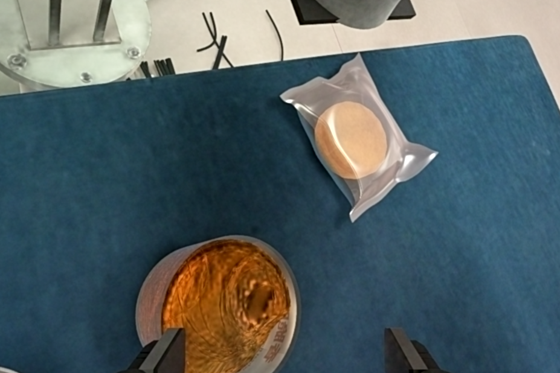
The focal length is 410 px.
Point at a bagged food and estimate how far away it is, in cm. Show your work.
Location: (331, 116)
Edges: (314, 78), (394, 186)
Size in pixels = √((394 − 314)² + (186 − 78)²) = 134 px
True size ≈ 12.3 cm
Depth = focal length × true size ÷ size in pixels = 410 × 12.3 ÷ 134 = 37.6 cm
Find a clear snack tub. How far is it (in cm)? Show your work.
Location: (222, 280)
Edges: (163, 258), (284, 363)
Size in pixels = √((284 − 163)² + (363 − 258)²) = 160 px
True size ≈ 9.4 cm
Depth = focal length × true size ÷ size in pixels = 410 × 9.4 ÷ 160 = 24.1 cm
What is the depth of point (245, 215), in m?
0.321
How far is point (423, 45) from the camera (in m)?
0.500
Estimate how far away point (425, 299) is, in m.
0.382
